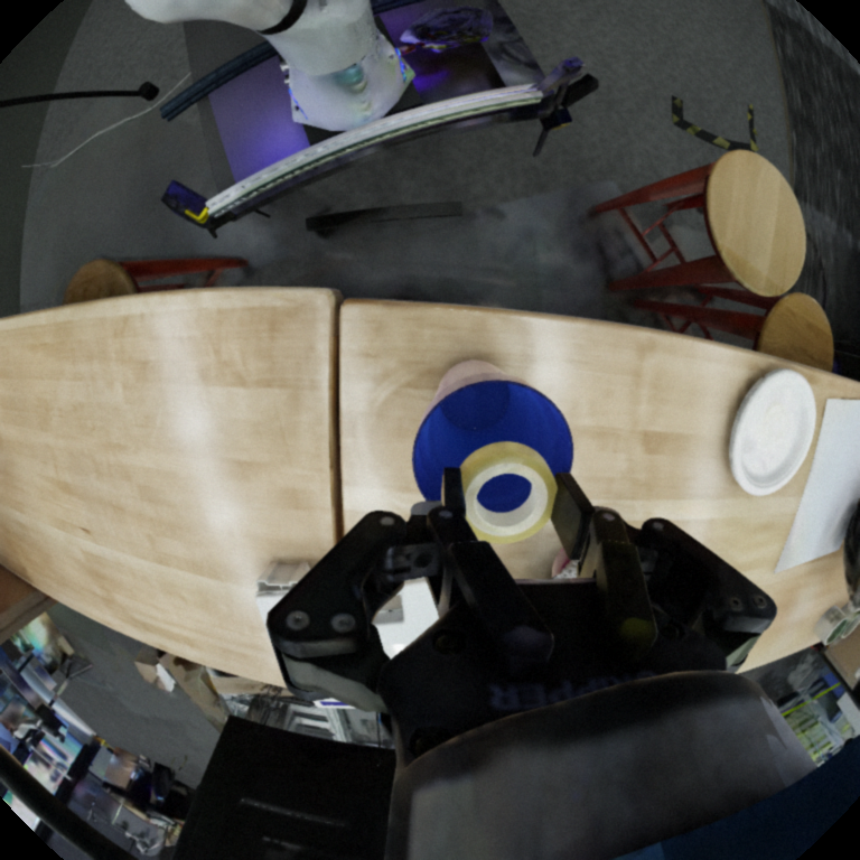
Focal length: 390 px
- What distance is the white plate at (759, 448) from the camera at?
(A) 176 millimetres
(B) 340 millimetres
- B
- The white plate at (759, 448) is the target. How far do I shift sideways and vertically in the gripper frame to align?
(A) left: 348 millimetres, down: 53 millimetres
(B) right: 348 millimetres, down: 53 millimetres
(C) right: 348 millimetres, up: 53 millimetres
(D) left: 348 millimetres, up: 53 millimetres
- B
